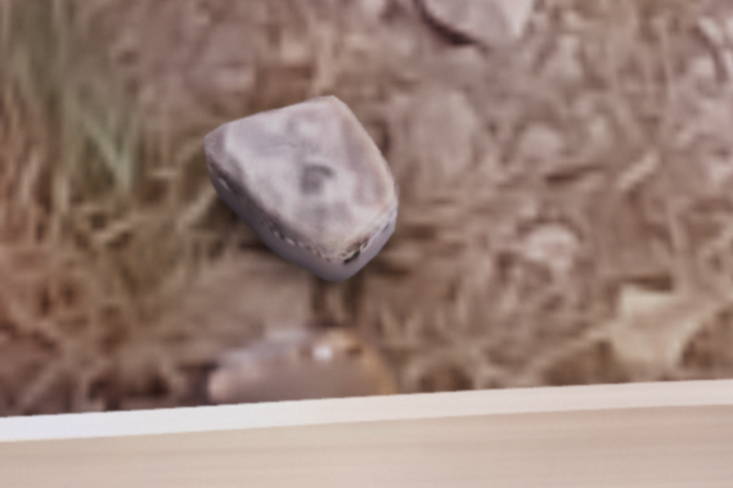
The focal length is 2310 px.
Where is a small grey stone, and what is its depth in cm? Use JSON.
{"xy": [266, 167], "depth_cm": 50.2}
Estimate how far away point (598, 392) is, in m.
0.462
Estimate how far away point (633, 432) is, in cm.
46.4
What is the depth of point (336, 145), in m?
0.507
